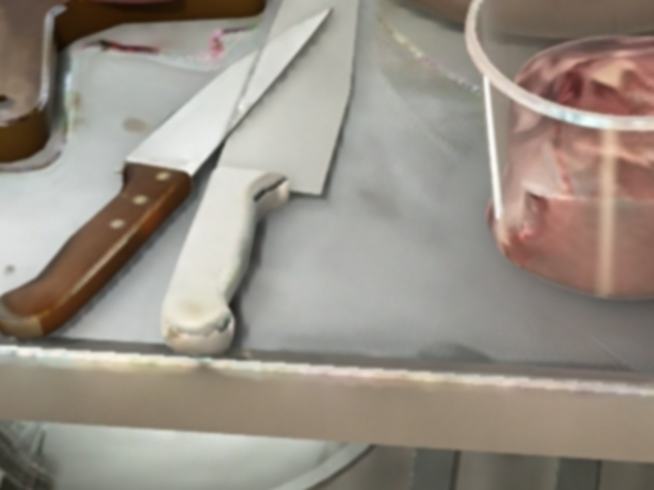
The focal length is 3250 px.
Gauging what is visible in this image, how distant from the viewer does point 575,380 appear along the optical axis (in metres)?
1.408

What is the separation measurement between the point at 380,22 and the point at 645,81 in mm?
220

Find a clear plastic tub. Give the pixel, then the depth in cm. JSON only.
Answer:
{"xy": [598, 156], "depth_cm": 140.7}

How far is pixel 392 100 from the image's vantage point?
158.6cm

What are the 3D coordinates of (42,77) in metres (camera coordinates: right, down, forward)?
(-0.137, -0.081, 1.565)

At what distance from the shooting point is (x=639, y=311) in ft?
4.783

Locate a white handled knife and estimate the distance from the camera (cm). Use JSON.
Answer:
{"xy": [316, 98], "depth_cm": 158.0}

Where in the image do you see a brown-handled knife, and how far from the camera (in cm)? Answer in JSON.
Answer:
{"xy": [156, 198], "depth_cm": 150.0}

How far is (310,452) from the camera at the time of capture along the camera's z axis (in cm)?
229.5

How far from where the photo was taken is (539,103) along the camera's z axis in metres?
1.397

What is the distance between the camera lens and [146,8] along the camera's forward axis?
5.367ft

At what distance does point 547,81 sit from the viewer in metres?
1.487

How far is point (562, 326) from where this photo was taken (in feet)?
4.760

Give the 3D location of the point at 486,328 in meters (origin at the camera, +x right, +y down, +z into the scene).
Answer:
(0.071, 0.037, 1.451)
